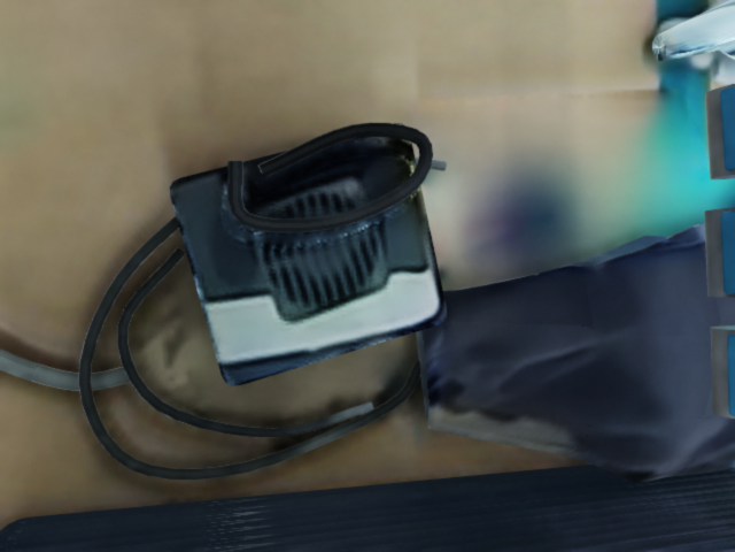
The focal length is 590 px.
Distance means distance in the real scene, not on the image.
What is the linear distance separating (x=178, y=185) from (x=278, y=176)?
1.28 inches

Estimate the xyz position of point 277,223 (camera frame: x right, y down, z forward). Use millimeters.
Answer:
(-29, -17, 191)

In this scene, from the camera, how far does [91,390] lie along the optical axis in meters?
0.222

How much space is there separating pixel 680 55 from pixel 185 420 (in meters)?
0.267

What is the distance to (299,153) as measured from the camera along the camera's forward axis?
19.1cm

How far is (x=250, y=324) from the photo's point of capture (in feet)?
0.655

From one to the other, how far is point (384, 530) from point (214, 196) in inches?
5.31

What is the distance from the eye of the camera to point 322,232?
0.670 ft

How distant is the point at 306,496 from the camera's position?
0.252 metres

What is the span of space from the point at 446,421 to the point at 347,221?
0.094 meters

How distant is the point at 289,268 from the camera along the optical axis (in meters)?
0.202

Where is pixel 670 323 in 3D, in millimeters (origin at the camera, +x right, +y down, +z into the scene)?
(123, 19, 240)

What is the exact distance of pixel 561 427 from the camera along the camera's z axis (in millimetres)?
237

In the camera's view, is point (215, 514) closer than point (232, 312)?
No

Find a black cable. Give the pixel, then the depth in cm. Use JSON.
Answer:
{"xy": [105, 306], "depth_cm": 21.8}

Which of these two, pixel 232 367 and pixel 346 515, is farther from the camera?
pixel 346 515

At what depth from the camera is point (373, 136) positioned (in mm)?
199

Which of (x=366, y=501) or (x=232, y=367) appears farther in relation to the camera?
(x=366, y=501)
